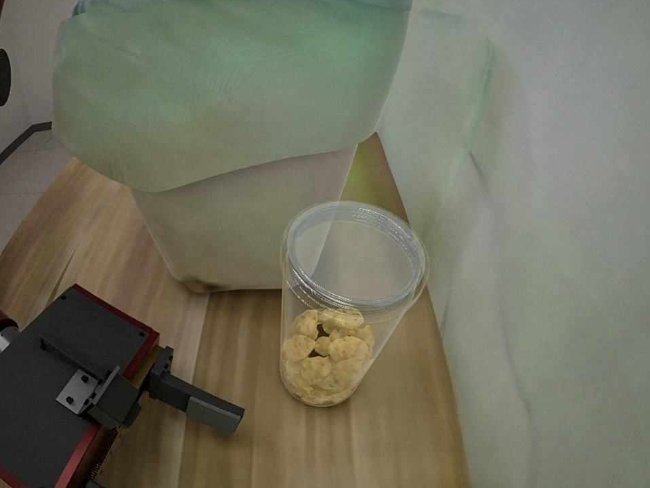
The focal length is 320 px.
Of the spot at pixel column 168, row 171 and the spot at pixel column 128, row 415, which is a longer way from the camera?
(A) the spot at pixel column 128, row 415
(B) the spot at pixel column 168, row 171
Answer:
(B)
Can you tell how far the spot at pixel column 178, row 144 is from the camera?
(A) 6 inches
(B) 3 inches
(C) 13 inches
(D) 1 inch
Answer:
(A)
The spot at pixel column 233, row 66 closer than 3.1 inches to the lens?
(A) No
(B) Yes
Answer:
(A)
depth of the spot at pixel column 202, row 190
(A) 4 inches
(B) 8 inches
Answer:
(B)
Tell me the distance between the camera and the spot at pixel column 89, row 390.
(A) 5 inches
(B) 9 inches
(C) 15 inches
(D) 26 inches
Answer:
(A)
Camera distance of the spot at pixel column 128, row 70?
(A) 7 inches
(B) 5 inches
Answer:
(B)
